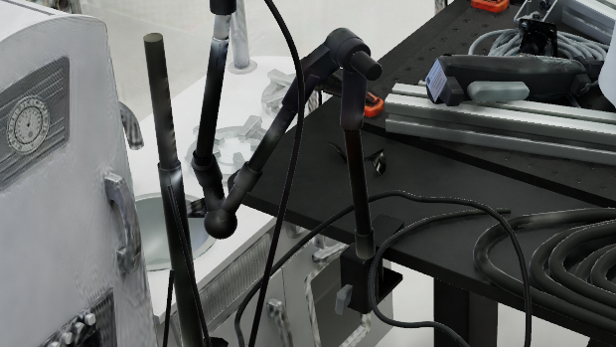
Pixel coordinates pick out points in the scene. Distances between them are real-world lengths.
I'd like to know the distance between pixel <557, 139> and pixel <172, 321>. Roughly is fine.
about 0.5 metres
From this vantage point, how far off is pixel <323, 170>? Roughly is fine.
about 1.4 metres
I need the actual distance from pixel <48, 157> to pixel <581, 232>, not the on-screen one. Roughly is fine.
about 0.5 metres
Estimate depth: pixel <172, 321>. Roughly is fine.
about 1.7 metres
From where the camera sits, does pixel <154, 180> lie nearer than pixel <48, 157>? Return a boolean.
false
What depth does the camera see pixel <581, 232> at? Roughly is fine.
about 1.3 metres
